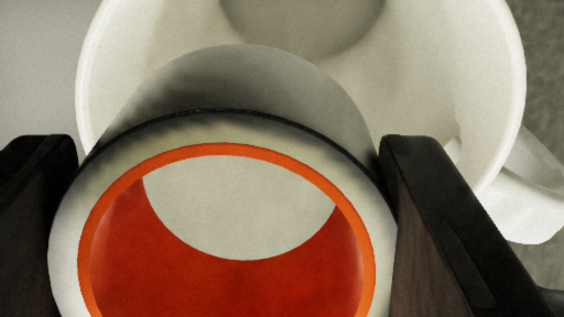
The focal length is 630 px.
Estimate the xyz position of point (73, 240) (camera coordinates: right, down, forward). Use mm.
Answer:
(-20, 8, 61)

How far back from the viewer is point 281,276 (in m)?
0.086

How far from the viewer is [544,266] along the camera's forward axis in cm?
122.2

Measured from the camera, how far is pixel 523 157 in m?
0.179

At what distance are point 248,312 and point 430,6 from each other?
11.4cm

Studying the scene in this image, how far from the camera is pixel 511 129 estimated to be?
0.127 m

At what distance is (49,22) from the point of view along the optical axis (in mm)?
228

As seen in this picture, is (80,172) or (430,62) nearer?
(80,172)

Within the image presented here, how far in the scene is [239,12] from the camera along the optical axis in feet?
0.710

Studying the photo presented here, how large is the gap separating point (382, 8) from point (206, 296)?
6.07 inches

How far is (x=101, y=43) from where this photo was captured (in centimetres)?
12.2

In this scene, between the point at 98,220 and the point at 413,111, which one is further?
the point at 413,111

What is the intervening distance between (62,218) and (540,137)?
1.114 meters

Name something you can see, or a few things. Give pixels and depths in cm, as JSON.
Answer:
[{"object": "tape roll", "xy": [90, 265], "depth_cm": 6.3}]

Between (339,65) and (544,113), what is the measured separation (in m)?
0.933

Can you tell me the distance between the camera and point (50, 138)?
2.64 inches

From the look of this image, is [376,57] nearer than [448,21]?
No

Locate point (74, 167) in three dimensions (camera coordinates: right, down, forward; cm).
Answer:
(-2.3, 0.1, 7.1)
